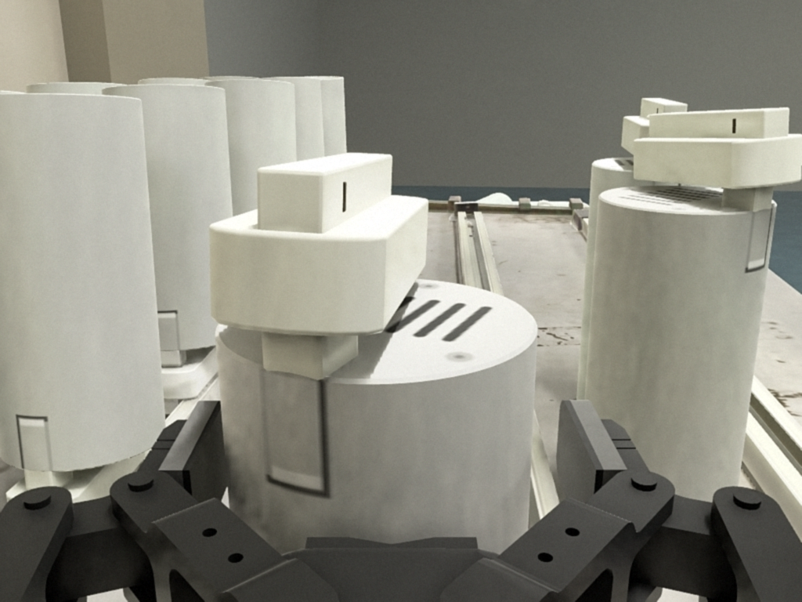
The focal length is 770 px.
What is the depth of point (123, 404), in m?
0.348
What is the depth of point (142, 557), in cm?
15.2
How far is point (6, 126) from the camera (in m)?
0.311
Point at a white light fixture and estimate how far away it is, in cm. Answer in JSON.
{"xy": [679, 331], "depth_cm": 32.7}
